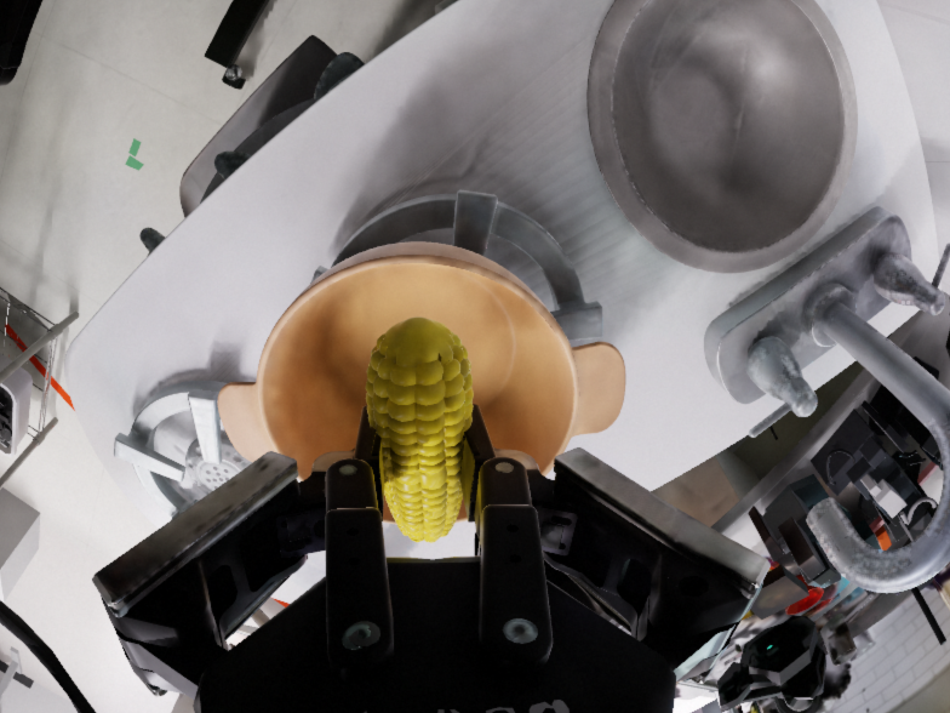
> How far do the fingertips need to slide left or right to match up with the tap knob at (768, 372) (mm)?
Right 179 mm.
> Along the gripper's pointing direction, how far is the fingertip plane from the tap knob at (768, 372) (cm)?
4.6 cm.
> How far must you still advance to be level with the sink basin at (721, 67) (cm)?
11.4 cm.
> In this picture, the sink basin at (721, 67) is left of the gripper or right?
Right.
